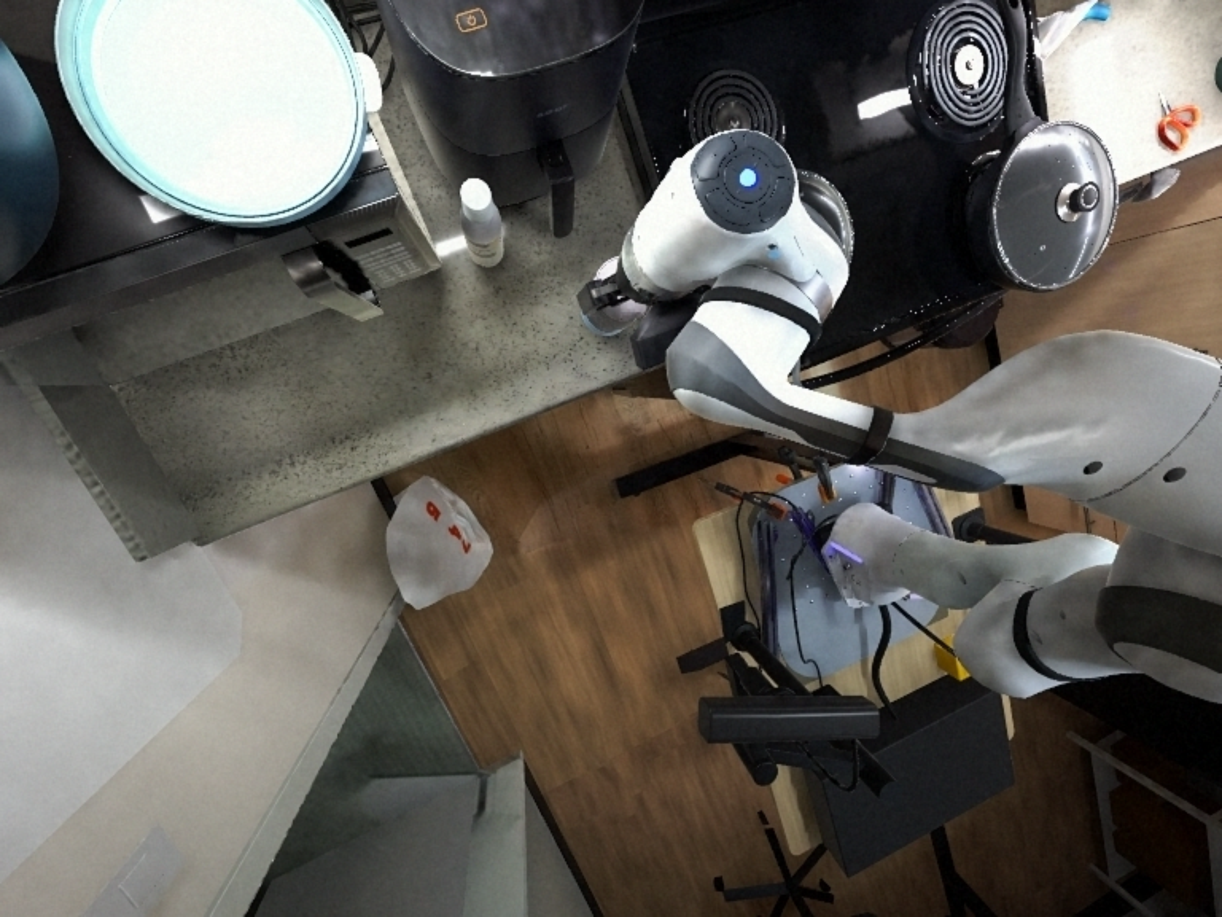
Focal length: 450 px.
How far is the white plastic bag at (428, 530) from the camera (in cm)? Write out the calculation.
Actual size: about 35.5 cm
Opposite edges: (409, 486), (457, 592)
Size in the image = sqrt((457 - 409)^2 + (592 - 486)^2) = 116 px
Depth = focal length * actual size / size in the image = 450 * 35.5 / 116 = 137.7 cm
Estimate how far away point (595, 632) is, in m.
1.786
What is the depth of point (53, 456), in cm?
53.8
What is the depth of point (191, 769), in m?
0.546
